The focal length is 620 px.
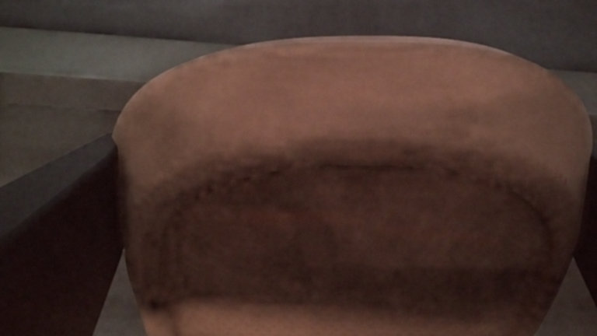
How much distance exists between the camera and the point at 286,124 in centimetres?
7.9

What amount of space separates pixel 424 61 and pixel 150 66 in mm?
60

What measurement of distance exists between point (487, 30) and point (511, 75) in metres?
0.044

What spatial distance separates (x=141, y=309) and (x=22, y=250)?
0.051m

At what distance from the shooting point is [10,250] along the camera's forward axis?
7.1 cm

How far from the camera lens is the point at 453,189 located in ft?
0.300

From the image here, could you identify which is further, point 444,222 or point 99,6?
point 99,6

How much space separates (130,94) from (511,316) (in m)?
0.088

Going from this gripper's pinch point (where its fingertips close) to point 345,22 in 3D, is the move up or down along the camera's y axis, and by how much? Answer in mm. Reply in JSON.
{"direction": "up", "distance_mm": 28}

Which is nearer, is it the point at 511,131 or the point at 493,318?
the point at 511,131

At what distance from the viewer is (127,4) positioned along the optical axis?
0.119 meters

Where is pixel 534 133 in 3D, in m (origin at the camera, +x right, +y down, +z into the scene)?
(0.032, -0.005, 0.084)

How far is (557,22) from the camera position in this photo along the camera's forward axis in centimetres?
12.2

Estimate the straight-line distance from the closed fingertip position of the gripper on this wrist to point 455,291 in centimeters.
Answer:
3.4

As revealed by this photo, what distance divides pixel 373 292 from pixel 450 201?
0.106ft

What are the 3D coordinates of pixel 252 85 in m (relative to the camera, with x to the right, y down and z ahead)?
(-0.006, -0.011, 0.081)

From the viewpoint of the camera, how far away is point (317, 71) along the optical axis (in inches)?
3.15

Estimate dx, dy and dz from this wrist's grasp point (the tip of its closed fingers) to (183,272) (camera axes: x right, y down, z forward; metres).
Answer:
(-0.028, 0.021, 0.003)

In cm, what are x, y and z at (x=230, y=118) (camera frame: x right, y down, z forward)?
(-0.9, -0.6, 8.1)

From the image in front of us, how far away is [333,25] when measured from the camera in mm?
123

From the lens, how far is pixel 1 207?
77 mm

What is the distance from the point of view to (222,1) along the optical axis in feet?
0.388

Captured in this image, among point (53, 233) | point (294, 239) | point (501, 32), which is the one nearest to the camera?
point (53, 233)

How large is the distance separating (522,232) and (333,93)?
45 mm

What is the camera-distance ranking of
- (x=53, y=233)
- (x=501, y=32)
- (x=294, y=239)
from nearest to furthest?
(x=53, y=233) → (x=294, y=239) → (x=501, y=32)

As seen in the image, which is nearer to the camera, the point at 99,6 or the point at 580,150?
the point at 580,150

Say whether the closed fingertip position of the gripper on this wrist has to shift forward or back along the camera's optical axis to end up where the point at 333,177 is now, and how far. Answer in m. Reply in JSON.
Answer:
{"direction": "back", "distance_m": 0.024}
